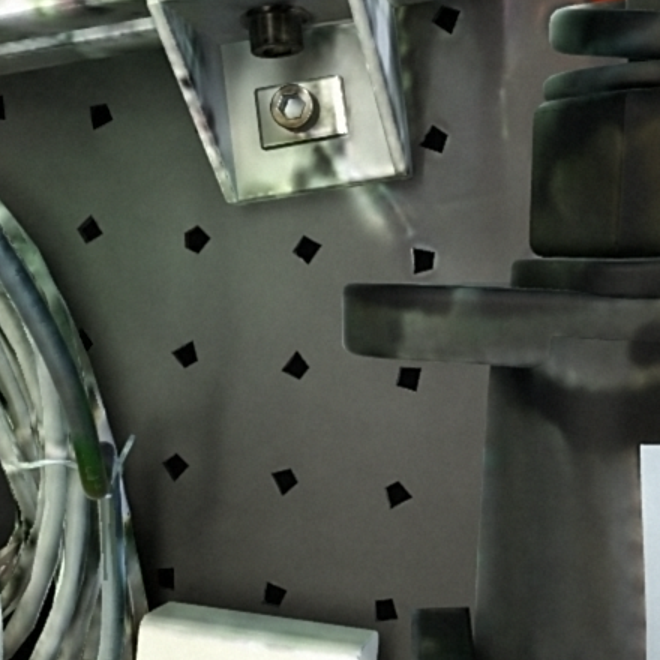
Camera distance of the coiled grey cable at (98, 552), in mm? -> The image puts the coiled grey cable at (98, 552) at a depth of 277 mm.
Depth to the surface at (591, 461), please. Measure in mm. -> The surface at (591, 461) appears at a camera distance of 130 mm.
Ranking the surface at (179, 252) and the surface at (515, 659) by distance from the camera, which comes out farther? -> Of the surface at (179, 252) and the surface at (515, 659), the more distant from the viewpoint is the surface at (179, 252).
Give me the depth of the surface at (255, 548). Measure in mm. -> The range from the camera to the surface at (255, 548) is 280 mm.
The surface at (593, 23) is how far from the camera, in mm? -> The camera sees the surface at (593, 23) at a depth of 131 mm.
